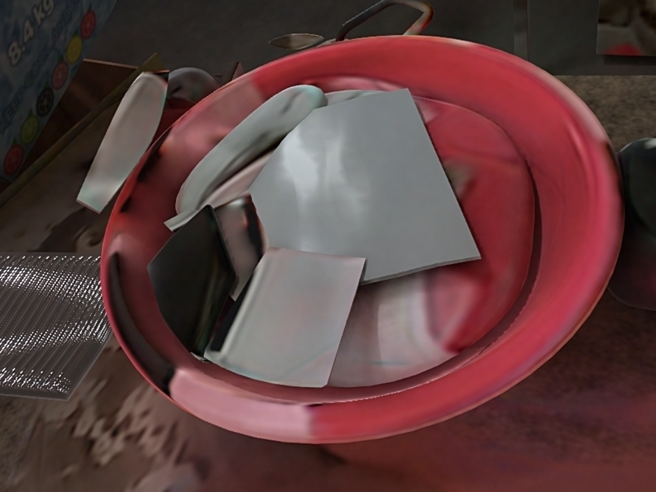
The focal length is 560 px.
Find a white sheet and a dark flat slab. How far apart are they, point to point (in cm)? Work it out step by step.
White sheet: pixel (386, 154), depth ≈ 43.0 cm
Dark flat slab: pixel (184, 300), depth ≈ 36.4 cm
Gap in the image plane ≈ 16.8 cm
Depth gap = 43.0 − 36.4 = 6.6 cm
Straight-line distance = √(gap in the image plane² + depth gap²) = √(16.8² + 6.6²) = 18.0 cm
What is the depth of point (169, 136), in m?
0.488
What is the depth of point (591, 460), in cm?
33.9
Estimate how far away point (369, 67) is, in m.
0.526
